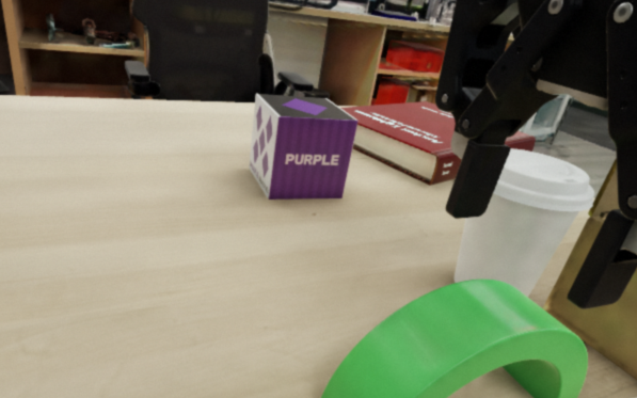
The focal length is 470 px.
lens-to-green arch block at (479, 341) distance	19.5 centimeters.
far object the spot at pixel (484, 378) vs the spot at pixel (487, 236)	The spot at pixel (487, 236).
range to the spot at pixel (0, 253)	30.4 centimeters.
3D dist the spot at pixel (0, 253) to the green arch block at (479, 341)	30.4 centimeters.
